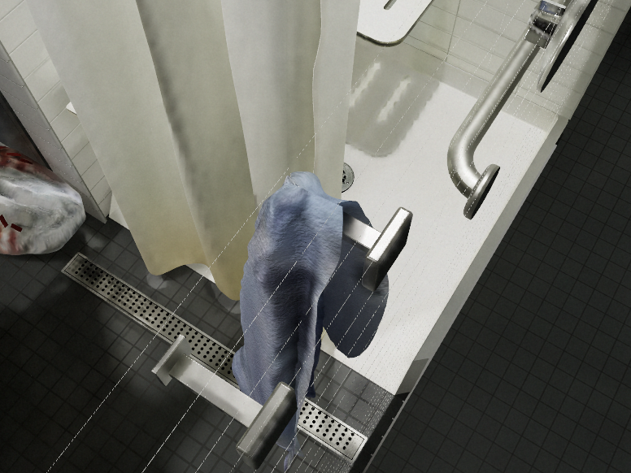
How far does the white plastic bag near 29,214 lie from the point of view of this shot in m? Roughly is fine.
about 1.6 m
Q: distance between the point at 19,213 and the point at 254,126 in m? Roughly is fine.
about 0.9 m
How much distance separates the camera from the point at 200,318 in m? Roughly is fine.
about 1.8 m
Give me the direct distance from the point at 135,340 to the white plastic bag near 29,214. In m, please. Roughly is fine.
about 0.4 m
Report the depth value at the point at 415,465. In m, please. Roughly is fine.
about 1.6 m
I need the actual distance from the point at 515,368 to the point at 200,318, not the on-screen one. In m, please. Roughly is fine.
about 0.8 m
Is the point at 254,126 nearer the camera than the point at 542,336, or is it the reverse?
the point at 254,126
